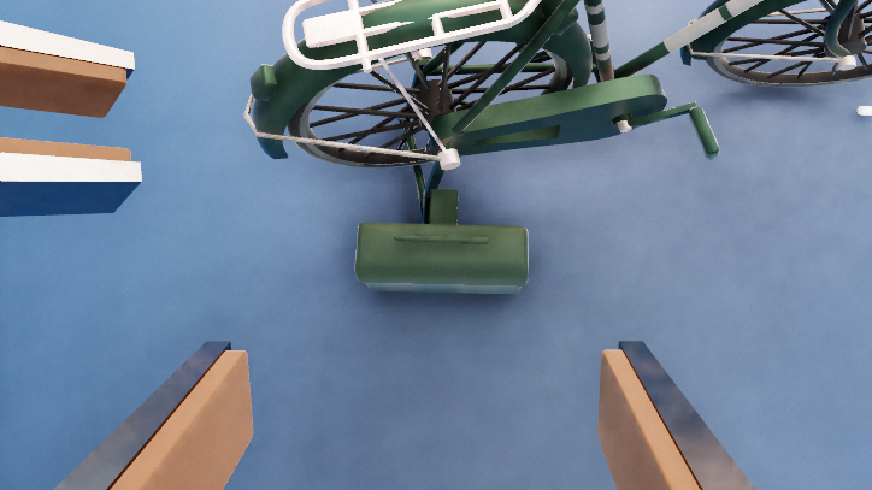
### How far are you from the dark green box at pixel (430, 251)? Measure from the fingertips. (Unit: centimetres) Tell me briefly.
About 4.5 cm from the dark green box at pixel (430, 251).

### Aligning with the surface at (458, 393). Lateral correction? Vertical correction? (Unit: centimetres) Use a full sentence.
The offset is 0.5 cm to the right and 3.7 cm down.

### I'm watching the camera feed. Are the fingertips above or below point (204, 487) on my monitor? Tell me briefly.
The fingertips appear above point (204, 487) in the photo.

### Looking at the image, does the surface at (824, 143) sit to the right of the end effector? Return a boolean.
True

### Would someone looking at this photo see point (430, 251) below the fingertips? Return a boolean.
False.

